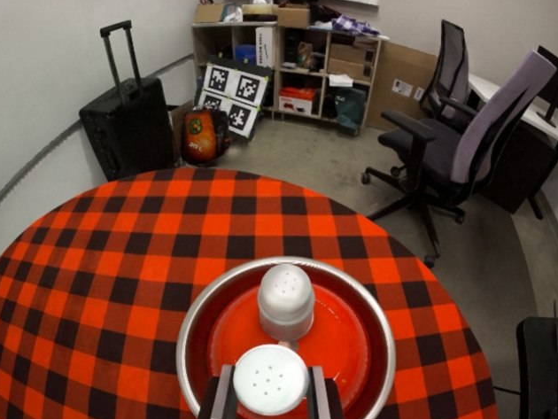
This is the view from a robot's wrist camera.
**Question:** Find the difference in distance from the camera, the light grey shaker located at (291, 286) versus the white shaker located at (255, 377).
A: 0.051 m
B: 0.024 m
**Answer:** A: 0.051 m

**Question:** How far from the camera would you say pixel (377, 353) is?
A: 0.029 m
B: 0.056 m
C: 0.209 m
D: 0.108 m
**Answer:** C: 0.209 m

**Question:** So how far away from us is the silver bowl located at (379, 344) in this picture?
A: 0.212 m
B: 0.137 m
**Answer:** A: 0.212 m

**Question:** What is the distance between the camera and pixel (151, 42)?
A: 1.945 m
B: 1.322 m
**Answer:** B: 1.322 m

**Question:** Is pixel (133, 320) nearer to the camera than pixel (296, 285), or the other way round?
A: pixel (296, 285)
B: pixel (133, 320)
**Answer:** A: pixel (296, 285)

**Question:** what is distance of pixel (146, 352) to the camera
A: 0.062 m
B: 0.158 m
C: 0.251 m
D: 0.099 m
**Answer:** C: 0.251 m

